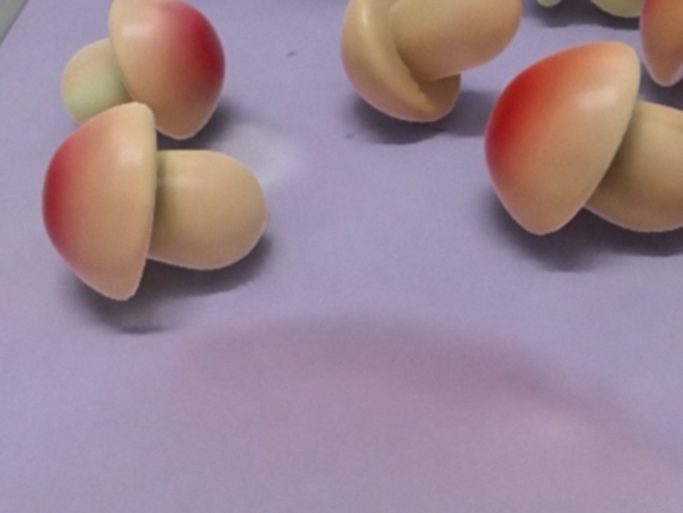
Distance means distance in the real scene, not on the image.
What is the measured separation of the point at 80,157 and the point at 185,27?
103mm

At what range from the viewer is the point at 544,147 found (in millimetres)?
252

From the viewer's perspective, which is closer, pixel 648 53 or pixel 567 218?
pixel 567 218

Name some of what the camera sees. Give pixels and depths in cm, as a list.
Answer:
- pale yellow mushroom (433, 18): 30.8 cm

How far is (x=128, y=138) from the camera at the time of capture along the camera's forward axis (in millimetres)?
236

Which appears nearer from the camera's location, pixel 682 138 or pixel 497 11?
pixel 682 138

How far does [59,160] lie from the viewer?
9.50 inches

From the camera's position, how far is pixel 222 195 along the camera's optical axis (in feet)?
0.837

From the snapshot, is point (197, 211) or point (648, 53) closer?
point (197, 211)

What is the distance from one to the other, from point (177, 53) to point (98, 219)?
0.354ft

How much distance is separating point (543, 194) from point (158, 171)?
0.124 m

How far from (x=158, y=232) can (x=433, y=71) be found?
139mm

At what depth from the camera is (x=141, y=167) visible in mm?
232

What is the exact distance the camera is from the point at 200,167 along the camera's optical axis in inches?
10.11

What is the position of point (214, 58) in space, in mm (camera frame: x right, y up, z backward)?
(-55, 85, -327)

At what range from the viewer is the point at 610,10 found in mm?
404

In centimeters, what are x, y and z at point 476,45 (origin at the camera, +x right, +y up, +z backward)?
(5.1, 8.2, -30.8)

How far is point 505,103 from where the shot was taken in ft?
0.877
